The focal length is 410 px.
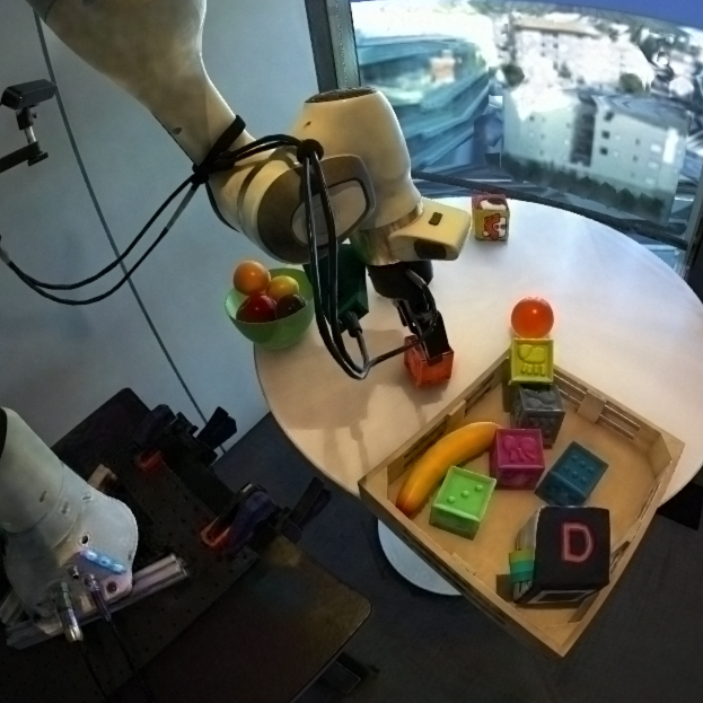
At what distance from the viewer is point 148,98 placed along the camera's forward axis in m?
0.27

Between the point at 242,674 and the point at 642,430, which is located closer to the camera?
the point at 242,674

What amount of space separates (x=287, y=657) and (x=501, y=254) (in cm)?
80.5

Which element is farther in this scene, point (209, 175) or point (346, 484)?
point (346, 484)

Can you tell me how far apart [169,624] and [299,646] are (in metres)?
0.16

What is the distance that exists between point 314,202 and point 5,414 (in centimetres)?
33.5

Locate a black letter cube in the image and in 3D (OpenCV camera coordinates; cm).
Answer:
[563, 548], at (19.1, 18.2, 30.8)

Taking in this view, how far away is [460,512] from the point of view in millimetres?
380

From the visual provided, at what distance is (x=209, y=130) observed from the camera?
1.094ft

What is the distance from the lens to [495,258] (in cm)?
80.1

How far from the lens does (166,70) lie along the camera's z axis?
0.781 ft

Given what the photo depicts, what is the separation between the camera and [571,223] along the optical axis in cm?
88.7

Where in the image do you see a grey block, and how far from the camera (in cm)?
(548, 405), 45.2 cm

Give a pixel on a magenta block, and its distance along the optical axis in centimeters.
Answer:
(525, 468), 40.4 centimeters

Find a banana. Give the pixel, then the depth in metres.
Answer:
(449, 449), 0.454 metres

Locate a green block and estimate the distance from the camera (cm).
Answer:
(462, 492), 39.9 cm

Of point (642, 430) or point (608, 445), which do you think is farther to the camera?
point (608, 445)

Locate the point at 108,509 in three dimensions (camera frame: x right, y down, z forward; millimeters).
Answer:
(-292, 197, 412)

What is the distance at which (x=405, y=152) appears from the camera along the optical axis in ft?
1.14

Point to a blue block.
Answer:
[583, 471]

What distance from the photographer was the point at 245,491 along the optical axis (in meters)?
0.48

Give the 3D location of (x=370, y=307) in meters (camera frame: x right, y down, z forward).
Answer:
(0.034, -0.079, 0.728)

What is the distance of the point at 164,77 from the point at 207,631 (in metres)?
0.57
